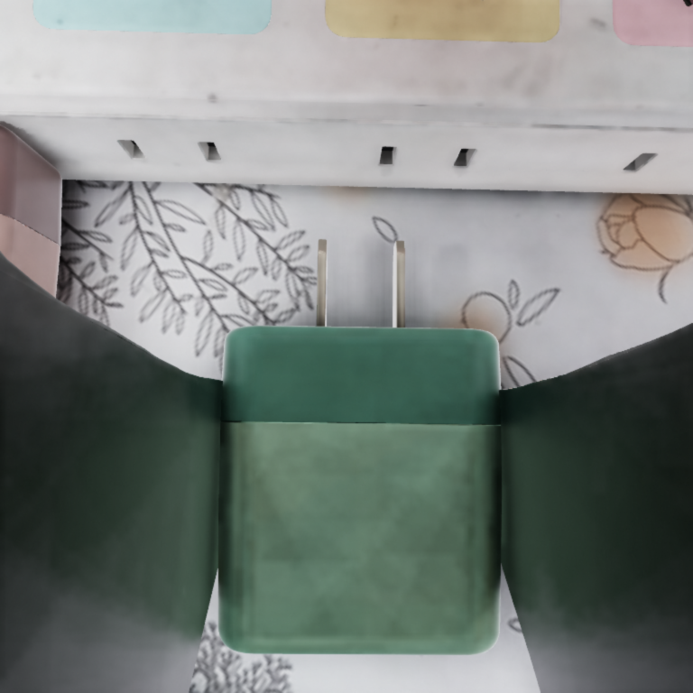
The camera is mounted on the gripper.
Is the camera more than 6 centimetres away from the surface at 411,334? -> yes
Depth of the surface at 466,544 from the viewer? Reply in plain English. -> 8.7 centimetres from the camera.
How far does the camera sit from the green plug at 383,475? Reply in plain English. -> 8.8 centimetres from the camera.
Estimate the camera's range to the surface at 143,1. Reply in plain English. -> It's roughly 9.1 centimetres from the lens.
